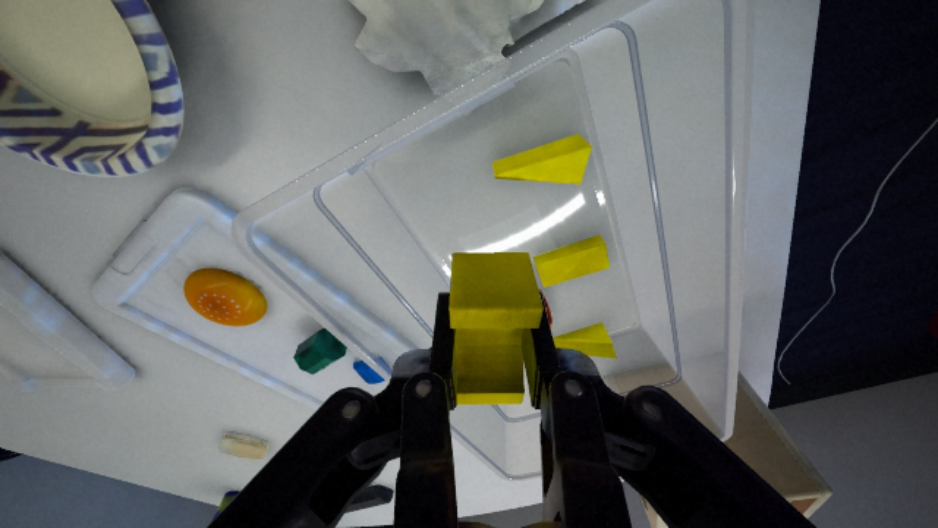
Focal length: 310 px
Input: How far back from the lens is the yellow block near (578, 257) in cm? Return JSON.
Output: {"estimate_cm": 26.4}
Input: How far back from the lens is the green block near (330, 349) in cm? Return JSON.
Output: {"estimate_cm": 31.3}
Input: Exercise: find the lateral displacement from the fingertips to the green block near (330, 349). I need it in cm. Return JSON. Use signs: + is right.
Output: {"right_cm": -14.7}
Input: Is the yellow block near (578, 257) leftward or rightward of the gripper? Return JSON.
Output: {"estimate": "right"}
